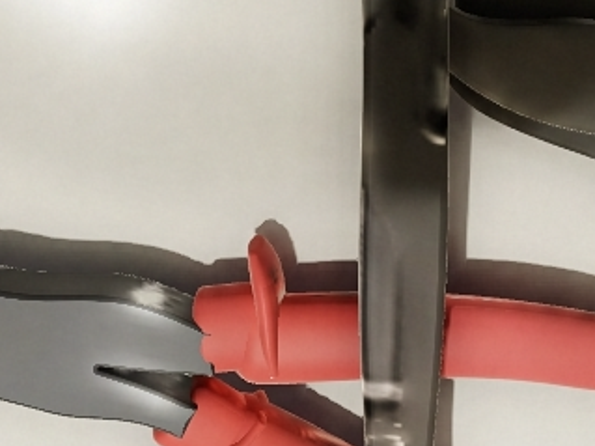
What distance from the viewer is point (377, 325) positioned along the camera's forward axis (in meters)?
0.177

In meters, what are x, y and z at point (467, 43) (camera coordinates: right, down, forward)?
(0.023, -0.024, 0.164)

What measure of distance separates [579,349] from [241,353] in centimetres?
5.1

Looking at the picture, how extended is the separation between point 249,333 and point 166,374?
0.017 meters

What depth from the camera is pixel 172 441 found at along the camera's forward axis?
194mm

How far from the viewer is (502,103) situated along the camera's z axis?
0.169m

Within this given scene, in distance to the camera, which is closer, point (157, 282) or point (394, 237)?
point (394, 237)

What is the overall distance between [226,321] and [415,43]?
5.4 centimetres

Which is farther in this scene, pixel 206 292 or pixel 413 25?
pixel 206 292

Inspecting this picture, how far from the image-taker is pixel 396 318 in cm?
17.7

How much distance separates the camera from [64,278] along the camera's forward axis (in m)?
0.190

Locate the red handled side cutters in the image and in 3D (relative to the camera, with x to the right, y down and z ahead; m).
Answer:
[28,342], at (-0.040, 0.018, 0.187)

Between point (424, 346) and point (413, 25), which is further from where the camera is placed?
point (424, 346)

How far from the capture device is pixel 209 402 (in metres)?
0.193

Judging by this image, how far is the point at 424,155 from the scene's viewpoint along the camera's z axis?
165mm

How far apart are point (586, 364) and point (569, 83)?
0.045 meters

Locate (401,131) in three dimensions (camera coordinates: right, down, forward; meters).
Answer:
(0.014, -0.012, 0.164)

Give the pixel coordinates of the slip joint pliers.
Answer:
(523, 10)

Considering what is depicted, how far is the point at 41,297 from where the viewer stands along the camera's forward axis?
185mm
